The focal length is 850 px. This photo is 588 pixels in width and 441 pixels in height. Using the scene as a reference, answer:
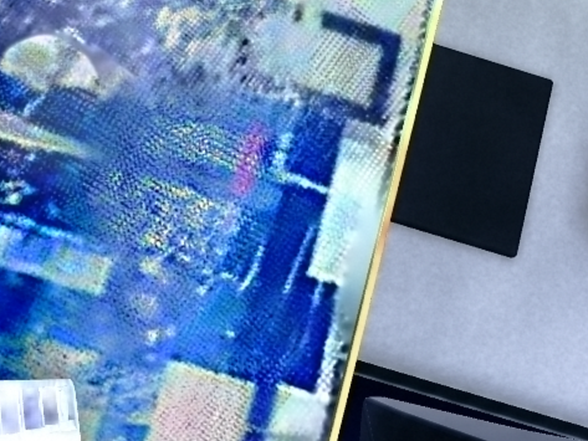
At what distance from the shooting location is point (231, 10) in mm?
294

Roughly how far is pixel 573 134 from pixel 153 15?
0.741m

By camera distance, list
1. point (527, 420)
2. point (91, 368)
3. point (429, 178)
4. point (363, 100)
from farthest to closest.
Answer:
point (527, 420)
point (429, 178)
point (363, 100)
point (91, 368)

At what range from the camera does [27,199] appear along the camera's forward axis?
0.266 metres

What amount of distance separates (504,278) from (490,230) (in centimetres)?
5.1

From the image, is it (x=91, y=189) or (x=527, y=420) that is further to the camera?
(x=527, y=420)

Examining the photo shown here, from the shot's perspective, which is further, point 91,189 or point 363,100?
point 363,100

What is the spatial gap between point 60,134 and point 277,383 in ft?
0.353

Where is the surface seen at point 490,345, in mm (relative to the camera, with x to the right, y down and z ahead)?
(193, 126, 878)

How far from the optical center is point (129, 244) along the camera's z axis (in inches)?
10.63

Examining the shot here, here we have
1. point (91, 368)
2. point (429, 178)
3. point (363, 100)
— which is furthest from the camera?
point (429, 178)

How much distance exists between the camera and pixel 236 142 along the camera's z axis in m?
0.285

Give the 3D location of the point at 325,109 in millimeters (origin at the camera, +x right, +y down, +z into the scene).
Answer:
(10, -37, 294)

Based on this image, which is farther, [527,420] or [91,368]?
[527,420]

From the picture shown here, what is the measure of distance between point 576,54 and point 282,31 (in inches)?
29.31

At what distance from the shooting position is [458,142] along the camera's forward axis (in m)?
0.909

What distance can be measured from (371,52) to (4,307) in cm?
15.1

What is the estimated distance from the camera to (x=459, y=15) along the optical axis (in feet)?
3.109

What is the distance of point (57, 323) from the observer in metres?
0.260

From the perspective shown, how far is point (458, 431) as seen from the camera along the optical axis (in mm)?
76

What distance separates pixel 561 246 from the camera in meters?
0.917

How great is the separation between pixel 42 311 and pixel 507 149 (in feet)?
2.396

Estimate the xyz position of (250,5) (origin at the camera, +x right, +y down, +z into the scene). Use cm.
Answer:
(-1.5, -7.4, 29.6)
